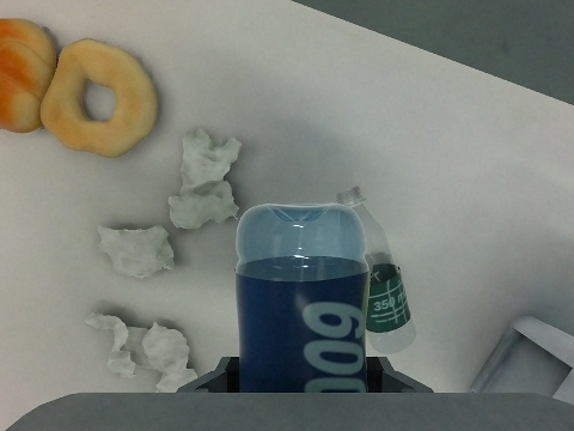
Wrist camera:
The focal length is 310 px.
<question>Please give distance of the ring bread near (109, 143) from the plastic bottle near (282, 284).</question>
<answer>~25.9 cm</answer>
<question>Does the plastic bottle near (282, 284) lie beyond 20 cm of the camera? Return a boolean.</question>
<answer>false</answer>
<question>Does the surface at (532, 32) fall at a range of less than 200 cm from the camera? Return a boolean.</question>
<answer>true</answer>
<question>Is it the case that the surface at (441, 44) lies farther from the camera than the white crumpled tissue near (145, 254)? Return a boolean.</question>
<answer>true</answer>
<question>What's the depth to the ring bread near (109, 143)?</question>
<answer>~30.1 cm</answer>
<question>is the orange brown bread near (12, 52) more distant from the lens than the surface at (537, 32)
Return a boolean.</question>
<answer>false</answer>
